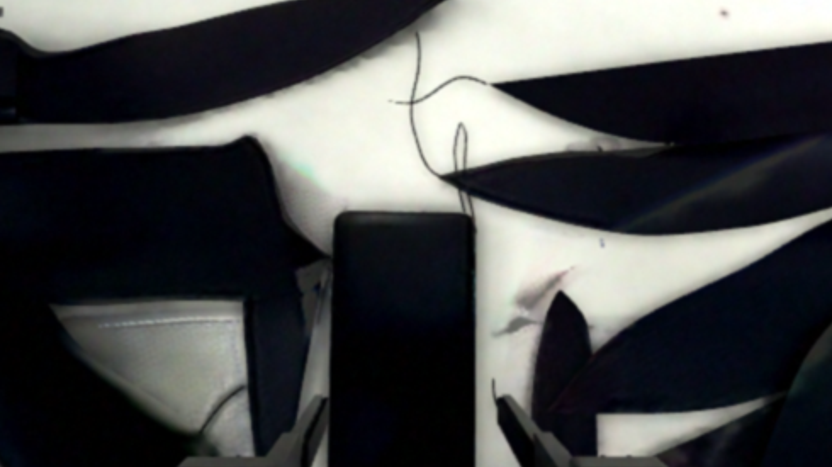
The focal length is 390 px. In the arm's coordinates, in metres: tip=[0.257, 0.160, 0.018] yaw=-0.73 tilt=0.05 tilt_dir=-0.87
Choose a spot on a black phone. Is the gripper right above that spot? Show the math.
Black phone: pixel (377, 369)
Going straight down, the gripper lands at: (409, 389)
Offset right in the picture ≈ -0.017 m
Offset up in the picture ≈ 0.012 m
Picture right, in the arm's axes = (cos(yaw), sin(yaw)) = (cos(-0.73), sin(-0.73)) = (0.745, -0.667)
Picture up, in the arm's axes = (-sin(yaw), cos(yaw)) = (0.667, 0.745)
Move = offset right * picture right + offset up * picture up = -0.017 * (0.745, -0.667) + 0.012 * (0.667, 0.745) = (-0.005, 0.020) m
Target = tip + move = (0.257, 0.160) + (-0.005, 0.020) = (0.252, 0.180) m
Length of the move = sqrt((-0.005)^2 + 0.020^2) = 0.021 m
Lined up (within 0.02 m)? 0.021 >= 0.02, so no
